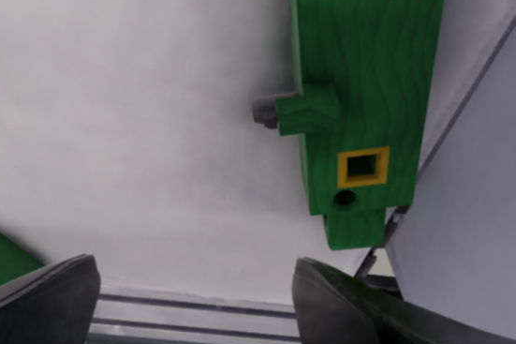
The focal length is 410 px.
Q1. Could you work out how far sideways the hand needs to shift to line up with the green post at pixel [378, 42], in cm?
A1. right: 5.4 cm

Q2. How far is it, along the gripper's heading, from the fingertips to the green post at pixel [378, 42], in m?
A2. 0.038 m

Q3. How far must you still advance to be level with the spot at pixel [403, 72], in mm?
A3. 38 mm

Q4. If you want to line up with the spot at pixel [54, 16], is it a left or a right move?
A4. left

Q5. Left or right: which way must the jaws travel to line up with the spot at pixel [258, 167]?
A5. right

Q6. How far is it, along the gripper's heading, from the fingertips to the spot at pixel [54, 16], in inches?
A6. 2.6 in

